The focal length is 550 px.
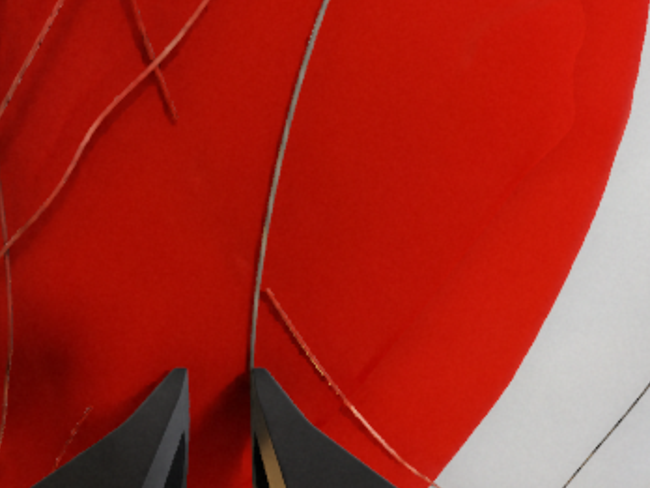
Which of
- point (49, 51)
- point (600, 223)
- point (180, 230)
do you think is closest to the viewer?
point (49, 51)

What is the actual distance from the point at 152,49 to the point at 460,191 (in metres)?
0.065

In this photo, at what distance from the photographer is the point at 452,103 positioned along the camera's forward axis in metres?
0.102

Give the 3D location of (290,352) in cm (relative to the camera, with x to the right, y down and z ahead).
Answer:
(-0.8, 2.4, 12.2)

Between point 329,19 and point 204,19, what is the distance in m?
0.021

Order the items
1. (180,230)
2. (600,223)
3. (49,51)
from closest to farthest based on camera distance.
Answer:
(49,51) < (180,230) < (600,223)

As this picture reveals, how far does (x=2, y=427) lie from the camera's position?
0.383 ft

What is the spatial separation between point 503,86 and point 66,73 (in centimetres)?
8.1

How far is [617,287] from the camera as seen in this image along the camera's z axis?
0.447ft

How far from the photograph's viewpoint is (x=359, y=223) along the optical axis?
110mm

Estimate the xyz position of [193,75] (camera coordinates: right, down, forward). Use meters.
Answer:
(-0.022, -0.030, 0.091)

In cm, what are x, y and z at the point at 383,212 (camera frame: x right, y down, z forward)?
(1.2, -0.6, 11.0)

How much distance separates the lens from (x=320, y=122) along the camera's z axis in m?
0.099

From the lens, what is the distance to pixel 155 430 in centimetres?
8.0

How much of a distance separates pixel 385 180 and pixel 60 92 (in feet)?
0.207

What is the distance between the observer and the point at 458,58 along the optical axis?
0.321 ft

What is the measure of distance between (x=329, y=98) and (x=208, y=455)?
94mm

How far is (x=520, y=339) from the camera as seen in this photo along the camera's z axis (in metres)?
0.135

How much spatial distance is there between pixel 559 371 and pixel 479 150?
0.251ft

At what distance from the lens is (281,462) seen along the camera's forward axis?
0.236 ft

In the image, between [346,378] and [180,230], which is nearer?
[180,230]

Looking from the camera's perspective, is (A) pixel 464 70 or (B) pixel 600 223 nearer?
(A) pixel 464 70

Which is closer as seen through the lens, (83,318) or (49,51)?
(49,51)
